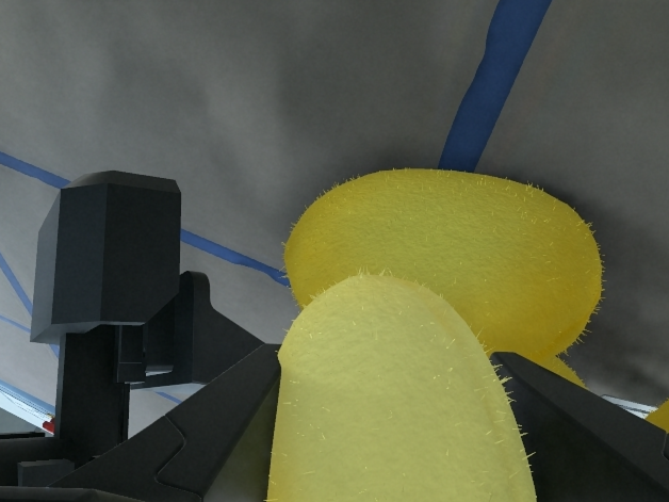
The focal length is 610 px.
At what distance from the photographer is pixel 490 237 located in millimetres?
143

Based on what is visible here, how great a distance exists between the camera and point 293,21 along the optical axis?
0.514 ft

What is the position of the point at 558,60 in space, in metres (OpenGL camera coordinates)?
(0.050, 0.042, -0.136)

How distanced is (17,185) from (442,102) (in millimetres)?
229

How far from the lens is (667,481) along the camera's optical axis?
0.06 m

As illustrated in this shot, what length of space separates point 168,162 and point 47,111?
0.05 meters

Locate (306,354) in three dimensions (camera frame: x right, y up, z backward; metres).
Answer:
(-0.004, -0.015, -0.090)

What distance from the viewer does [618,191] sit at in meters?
0.16

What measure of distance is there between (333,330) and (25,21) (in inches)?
6.85

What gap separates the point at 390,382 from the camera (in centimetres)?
8.2

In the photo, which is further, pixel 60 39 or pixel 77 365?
pixel 60 39

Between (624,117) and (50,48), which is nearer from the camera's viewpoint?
(624,117)

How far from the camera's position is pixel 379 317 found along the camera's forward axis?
0.285 ft

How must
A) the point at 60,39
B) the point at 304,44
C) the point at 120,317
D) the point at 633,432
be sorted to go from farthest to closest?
the point at 60,39 → the point at 304,44 → the point at 120,317 → the point at 633,432

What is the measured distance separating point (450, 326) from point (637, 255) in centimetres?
10.5

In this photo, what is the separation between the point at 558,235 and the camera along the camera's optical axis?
0.15 m

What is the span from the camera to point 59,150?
0.831 feet
